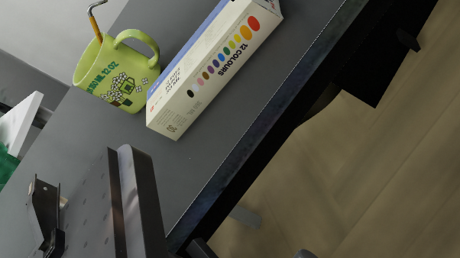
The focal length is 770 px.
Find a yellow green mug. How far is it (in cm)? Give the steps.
Location: (121, 80)
Edge pixels: (103, 99), (139, 29)
Size in pixels = sqrt((139 - 103)**2 + (99 - 29)**2) = 79 px
Real size ~ 11.2 cm
Distance = focal length * real size / size in pixels = 770 * 11.2 / 79 = 109.2 cm
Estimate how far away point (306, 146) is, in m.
2.129
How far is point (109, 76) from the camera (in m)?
1.049
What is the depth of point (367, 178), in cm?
183.3
